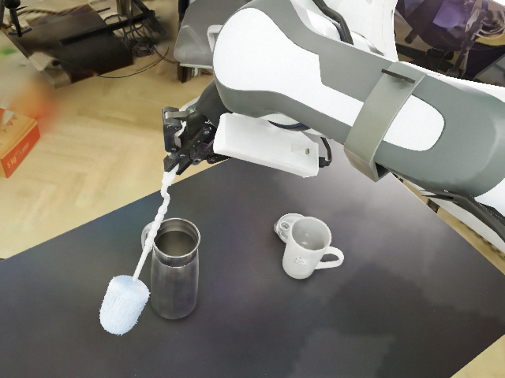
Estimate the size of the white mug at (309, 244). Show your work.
Physical span ≈ 10.8 cm
Endpoints: (284, 254), (331, 237)
Span in pixels = √((331 - 284)² + (254 - 237)²) = 50 px
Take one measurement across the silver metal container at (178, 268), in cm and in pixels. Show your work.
Physical span ≈ 8.8 cm
Endpoints: (151, 267), (198, 270)
Span in pixels = √((198 - 151)² + (270 - 267)²) = 47 px
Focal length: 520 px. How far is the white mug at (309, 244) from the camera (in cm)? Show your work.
Distance from the camera = focal length × physical span / span in pixels = 520 × 10.8 / 50 = 112.3 cm
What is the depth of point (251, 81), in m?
0.393
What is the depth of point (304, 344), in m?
1.030
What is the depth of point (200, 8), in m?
2.272
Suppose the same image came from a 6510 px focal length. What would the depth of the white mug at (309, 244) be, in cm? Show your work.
Distance from the camera = focal length × physical span / span in pixels = 6510 × 10.8 / 50 = 1406.2 cm
